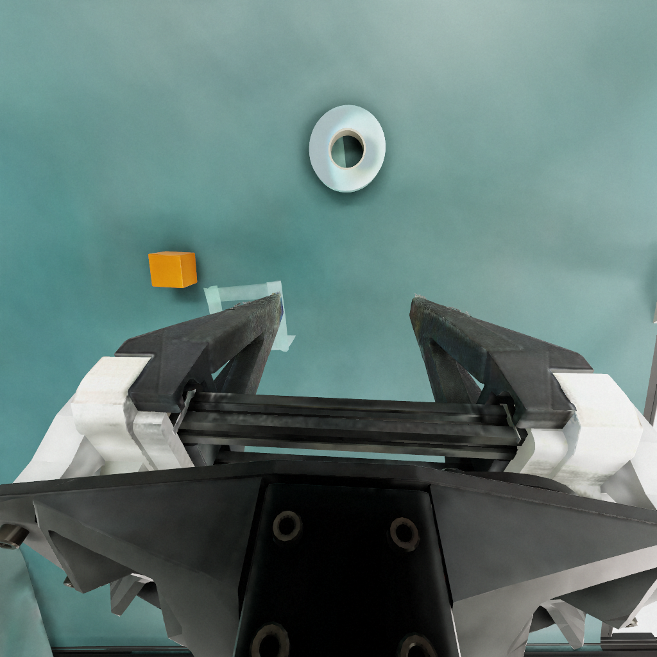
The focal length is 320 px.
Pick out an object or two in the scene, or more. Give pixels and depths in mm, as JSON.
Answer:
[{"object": "orange cube", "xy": [172, 263], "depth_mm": 241}]

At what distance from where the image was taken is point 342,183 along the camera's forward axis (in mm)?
227

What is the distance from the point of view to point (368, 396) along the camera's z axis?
29.4 cm

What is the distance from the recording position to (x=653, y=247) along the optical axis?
9.53 inches

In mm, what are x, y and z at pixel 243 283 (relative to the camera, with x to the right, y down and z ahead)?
(-70, -38, 269)

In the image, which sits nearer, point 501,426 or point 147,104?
point 501,426

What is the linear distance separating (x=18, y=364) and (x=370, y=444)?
14.76 inches

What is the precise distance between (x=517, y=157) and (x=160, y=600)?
29.2 cm

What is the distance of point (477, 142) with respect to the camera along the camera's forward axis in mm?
228

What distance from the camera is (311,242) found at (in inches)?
10.06

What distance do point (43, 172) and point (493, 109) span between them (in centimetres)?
33.6

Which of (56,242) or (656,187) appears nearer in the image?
(656,187)

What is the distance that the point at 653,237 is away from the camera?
240 millimetres

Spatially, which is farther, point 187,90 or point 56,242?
point 56,242

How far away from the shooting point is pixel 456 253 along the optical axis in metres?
0.252

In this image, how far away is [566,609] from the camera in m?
0.075

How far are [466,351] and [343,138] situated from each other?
0.196 meters

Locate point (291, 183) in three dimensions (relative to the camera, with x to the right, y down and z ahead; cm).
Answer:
(-2.8, -10.9, 24.3)
